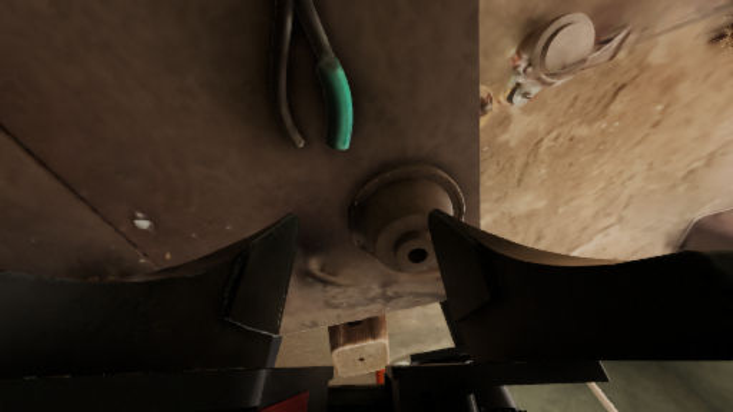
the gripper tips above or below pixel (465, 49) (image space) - below
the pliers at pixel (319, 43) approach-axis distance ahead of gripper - 3.3 inches
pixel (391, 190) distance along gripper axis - 1.5 inches
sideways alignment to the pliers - left by 0.9 inches
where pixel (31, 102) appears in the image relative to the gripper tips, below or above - above
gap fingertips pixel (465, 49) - 5.2 inches
